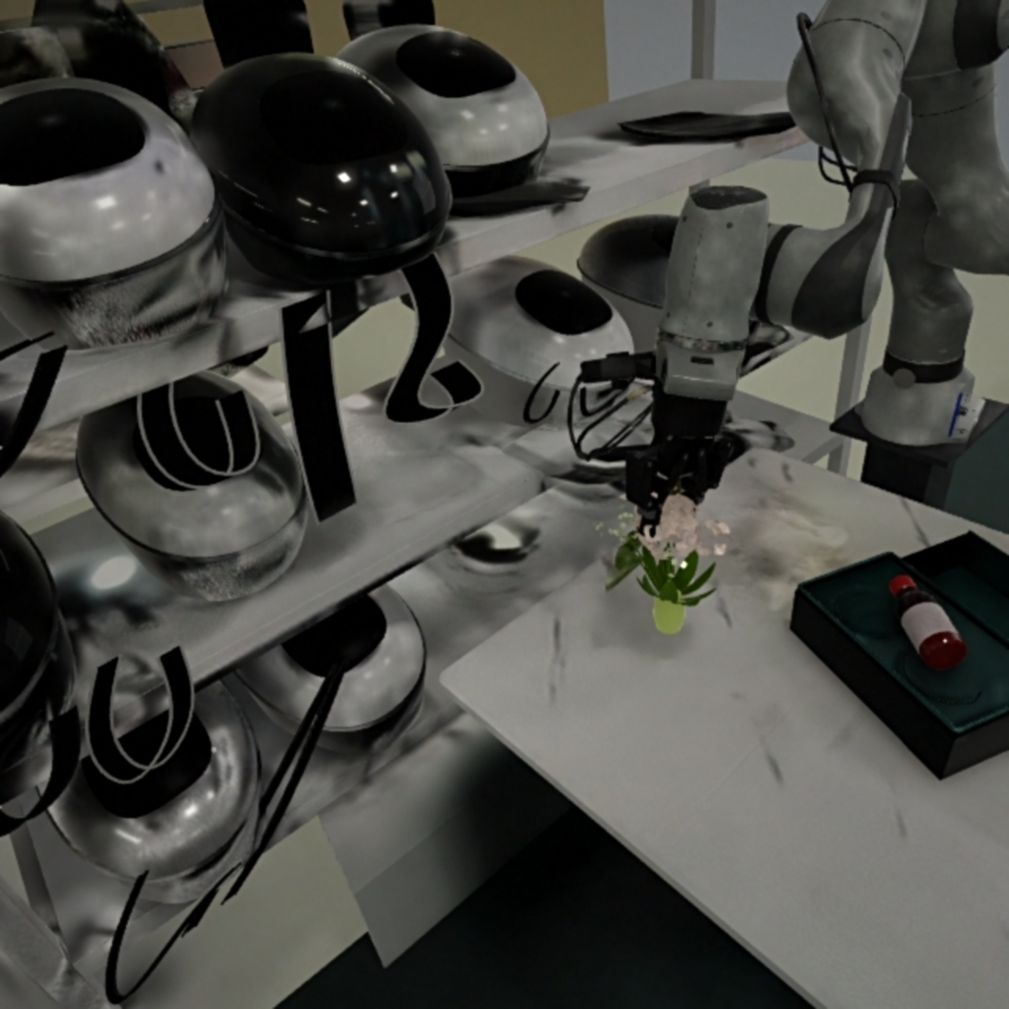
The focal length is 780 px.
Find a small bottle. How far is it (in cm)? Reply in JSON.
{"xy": [921, 615], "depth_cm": 82.9}
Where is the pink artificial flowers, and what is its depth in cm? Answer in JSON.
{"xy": [666, 615], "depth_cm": 91.1}
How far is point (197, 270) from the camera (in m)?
0.921
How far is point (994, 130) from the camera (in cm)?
100.5
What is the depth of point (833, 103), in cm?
78.5
